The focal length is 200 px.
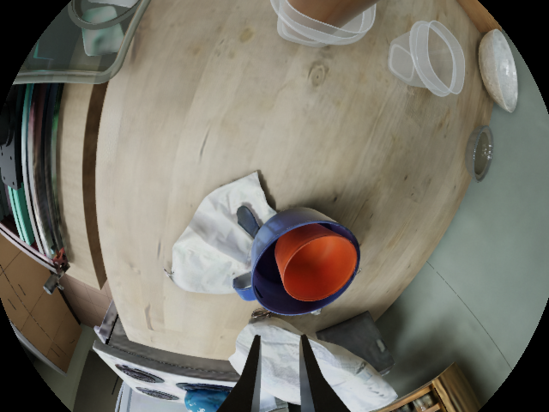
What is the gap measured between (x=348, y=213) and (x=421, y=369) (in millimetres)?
373

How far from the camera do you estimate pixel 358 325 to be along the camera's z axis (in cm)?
31.0

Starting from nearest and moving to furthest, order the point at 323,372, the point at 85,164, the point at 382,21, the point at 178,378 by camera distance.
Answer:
1. the point at 382,21
2. the point at 85,164
3. the point at 323,372
4. the point at 178,378

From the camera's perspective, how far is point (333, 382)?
0.219 meters

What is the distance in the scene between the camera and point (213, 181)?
0.175 m

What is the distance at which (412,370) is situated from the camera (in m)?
0.235

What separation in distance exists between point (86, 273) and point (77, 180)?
20.4 cm

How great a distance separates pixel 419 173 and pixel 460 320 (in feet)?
0.911

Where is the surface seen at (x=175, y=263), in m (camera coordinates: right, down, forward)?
(-0.112, 0.065, 0.201)

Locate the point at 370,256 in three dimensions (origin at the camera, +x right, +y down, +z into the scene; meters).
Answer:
(0.136, 0.072, 0.256)

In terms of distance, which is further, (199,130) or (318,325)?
(318,325)

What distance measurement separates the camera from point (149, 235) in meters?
0.187

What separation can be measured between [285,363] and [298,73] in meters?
0.362

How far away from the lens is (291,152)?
0.175 m

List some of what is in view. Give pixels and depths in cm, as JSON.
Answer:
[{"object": "pale green block", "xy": [115, 45], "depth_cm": 12.6}, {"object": "small round dish", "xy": [479, 149], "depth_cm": 20.4}, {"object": "crumpled white sheet", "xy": [206, 238], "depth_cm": 18.2}, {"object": "small orange container", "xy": [313, 260], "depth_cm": 21.9}, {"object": "clear lunchbox", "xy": [443, 71], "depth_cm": 11.7}]

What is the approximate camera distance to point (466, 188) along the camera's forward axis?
0.244m

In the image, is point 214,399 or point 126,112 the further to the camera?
point 214,399

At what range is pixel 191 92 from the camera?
5.41 inches
